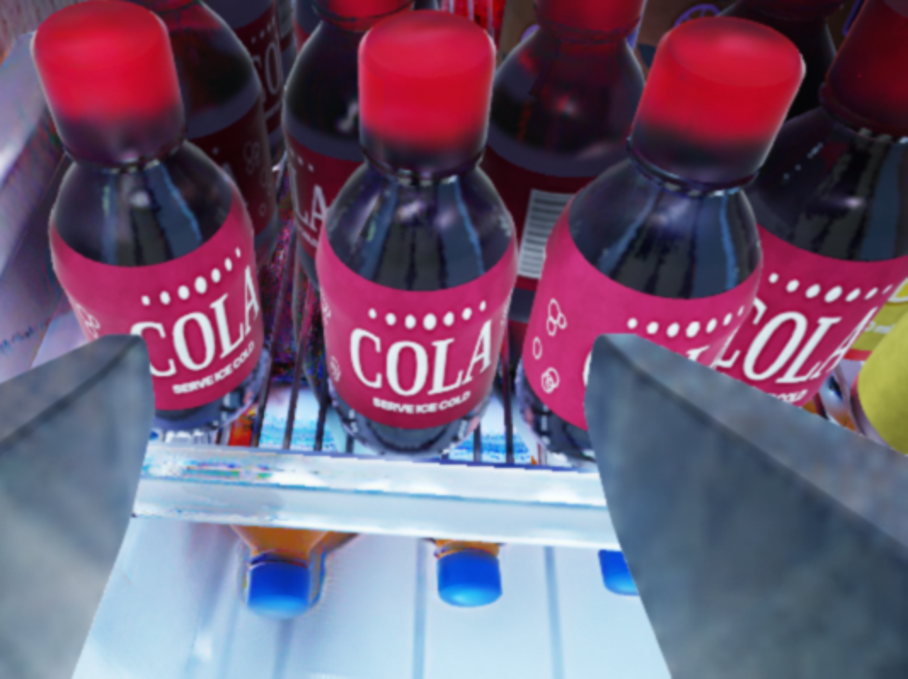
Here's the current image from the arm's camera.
(1) gripper-frame offset to the surface at <728, 118>?
A. 6.7 centimeters to the left, 1.6 centimeters up, 6.9 centimeters forward
B. 6.7 centimeters to the right, 1.6 centimeters up, 6.9 centimeters forward
Solution: B.
(2) How much more must the gripper move forward for its fingers to be level with the red capped cola bottle located at <423, 376>?
A. 9.3 centimeters
B. 5.0 centimeters
Solution: A.
(3) In the left-right direction, how far is the red capped cola bottle located at <423, 376> from the fingers (centimeters)?
Solution: 1.5 centimeters to the right.
(4) Is the gripper's aim off the surface at <574, 84> by no more than 3 centimeters?
A. Yes
B. No
Solution: B.
(5) How far should the hand move laterally to line up with the surface at <571, 232>?
A. 4.9 centimeters to the left
B. 4.9 centimeters to the right
Solution: B.
